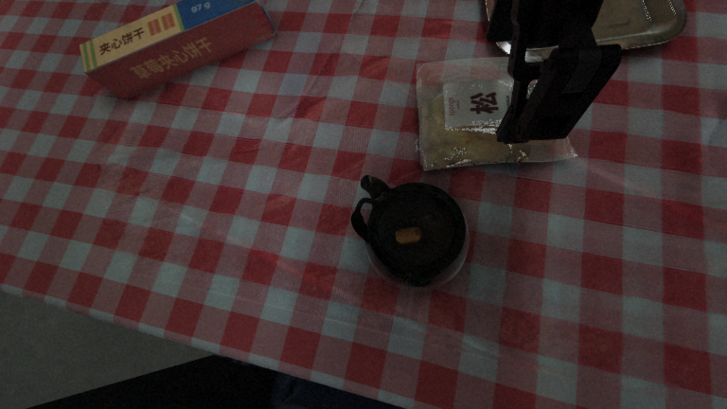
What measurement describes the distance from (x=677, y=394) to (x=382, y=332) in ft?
0.744

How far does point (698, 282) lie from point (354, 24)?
421 millimetres

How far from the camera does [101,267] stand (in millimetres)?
338

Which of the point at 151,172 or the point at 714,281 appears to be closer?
the point at 714,281

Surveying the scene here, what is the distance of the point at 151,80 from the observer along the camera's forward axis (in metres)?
0.389

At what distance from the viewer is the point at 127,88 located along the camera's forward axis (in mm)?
387

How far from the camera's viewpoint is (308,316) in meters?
0.294

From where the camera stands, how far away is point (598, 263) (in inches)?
10.74

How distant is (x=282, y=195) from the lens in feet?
1.092

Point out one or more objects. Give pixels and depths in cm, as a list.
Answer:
- black teapot (425, 277): 22.9 cm

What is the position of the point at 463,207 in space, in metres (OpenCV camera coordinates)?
(0.096, 0.003, 0.303)

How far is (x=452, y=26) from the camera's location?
1.193 ft

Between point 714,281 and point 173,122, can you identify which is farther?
point 173,122

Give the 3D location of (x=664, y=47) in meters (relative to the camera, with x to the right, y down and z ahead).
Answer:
(0.305, -0.159, 0.320)

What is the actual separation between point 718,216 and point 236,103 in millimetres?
485

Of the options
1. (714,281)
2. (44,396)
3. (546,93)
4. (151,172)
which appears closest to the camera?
(546,93)

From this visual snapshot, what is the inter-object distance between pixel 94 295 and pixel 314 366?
0.814 feet

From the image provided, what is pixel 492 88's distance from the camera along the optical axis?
0.269 metres
